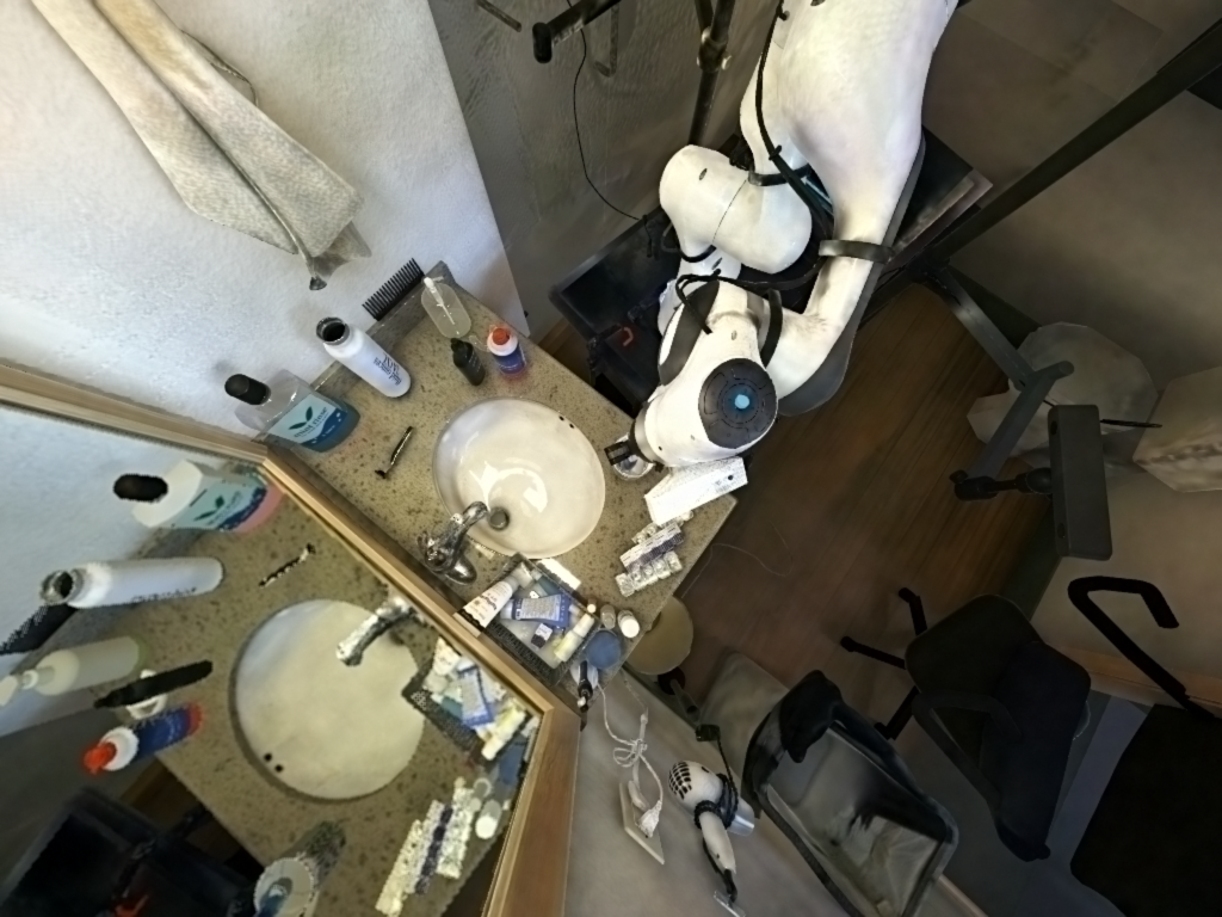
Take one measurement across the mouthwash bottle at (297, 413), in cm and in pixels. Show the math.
Actual size ≈ 11.9 cm
Endpoints: (284, 438), (312, 386)
Size in the image = √((312 - 284)² + (438 - 386)²) = 59 px
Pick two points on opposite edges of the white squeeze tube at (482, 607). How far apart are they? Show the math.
Actual size ≈ 11.5 cm
Endpoints: (464, 626), (507, 584)
Size in the image = √((507 - 464)² + (626 - 584)²) = 60 px
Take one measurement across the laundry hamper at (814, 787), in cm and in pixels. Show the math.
Actual size ≈ 34.3 cm
Endpoints: (776, 824), (877, 730)
Size in the image = √((877 - 776)² + (824 - 730)²) = 138 px
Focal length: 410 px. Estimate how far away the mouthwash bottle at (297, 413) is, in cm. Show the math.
Depth = focal length · actual size / size in the image = 410 · 11.9 / 59 = 82.7 cm
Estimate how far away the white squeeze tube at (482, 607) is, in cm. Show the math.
Depth = focal length · actual size / size in the image = 410 · 11.5 / 60 = 78.6 cm
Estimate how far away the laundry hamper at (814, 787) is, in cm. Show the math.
Depth = focal length · actual size / size in the image = 410 · 34.3 / 138 = 101.9 cm
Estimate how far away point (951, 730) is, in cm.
128.0
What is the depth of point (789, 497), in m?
1.868
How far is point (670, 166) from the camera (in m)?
0.634
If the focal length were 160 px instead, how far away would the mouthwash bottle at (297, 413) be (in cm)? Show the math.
Depth = focal length · actual size / size in the image = 160 · 11.9 / 59 = 32.3 cm
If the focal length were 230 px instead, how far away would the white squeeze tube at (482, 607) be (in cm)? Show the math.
Depth = focal length · actual size / size in the image = 230 · 11.5 / 60 = 44.1 cm
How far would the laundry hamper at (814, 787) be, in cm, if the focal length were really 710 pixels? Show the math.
Depth = focal length · actual size / size in the image = 710 · 34.3 / 138 = 176.5 cm
